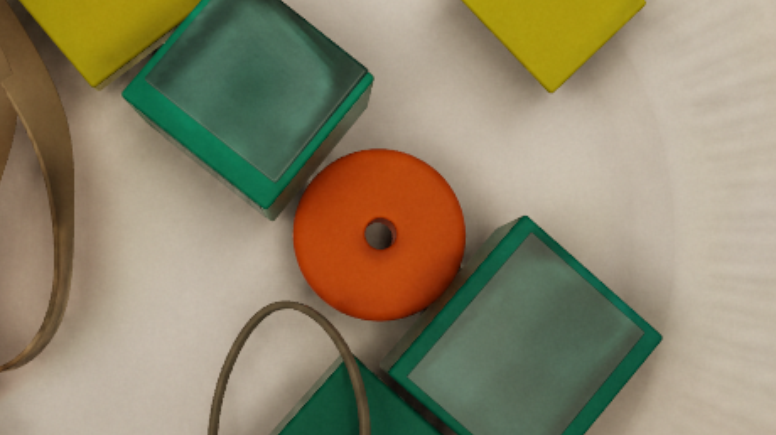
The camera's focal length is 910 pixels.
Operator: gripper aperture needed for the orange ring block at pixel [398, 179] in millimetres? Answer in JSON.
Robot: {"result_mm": 36}
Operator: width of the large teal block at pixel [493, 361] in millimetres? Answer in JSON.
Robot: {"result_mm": 38}
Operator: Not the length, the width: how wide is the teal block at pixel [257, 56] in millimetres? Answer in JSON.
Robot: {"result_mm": 38}
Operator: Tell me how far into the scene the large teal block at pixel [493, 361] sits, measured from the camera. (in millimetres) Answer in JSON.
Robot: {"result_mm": 171}
